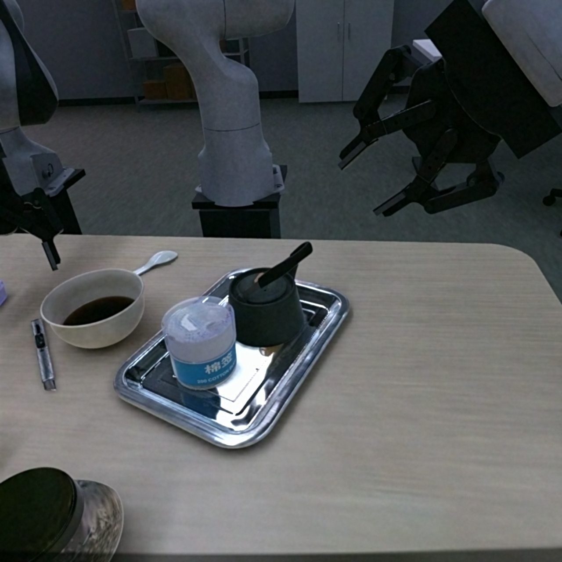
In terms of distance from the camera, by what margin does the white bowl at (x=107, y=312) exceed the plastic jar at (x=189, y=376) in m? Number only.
0.108
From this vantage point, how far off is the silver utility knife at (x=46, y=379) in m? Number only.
0.487
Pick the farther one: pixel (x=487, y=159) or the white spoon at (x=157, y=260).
white spoon at (x=157, y=260)
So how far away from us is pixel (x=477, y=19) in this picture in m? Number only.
0.225
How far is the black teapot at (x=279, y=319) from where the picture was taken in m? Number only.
0.496
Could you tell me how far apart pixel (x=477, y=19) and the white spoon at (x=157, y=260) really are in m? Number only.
0.550
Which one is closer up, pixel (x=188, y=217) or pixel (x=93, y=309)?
pixel (x=93, y=309)
